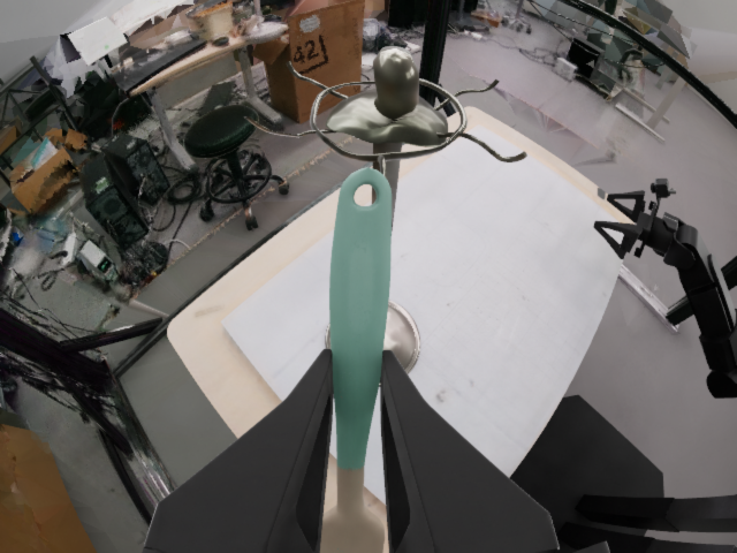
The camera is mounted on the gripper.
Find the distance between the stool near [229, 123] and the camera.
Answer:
113.0 cm.
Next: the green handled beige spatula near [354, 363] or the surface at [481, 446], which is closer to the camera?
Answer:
The green handled beige spatula near [354, 363].
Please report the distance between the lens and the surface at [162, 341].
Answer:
112.3 cm.
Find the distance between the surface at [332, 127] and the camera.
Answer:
16.6 cm.
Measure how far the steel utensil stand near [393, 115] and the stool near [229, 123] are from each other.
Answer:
121.7 cm.
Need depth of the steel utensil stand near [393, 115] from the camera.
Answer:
16.8 cm.
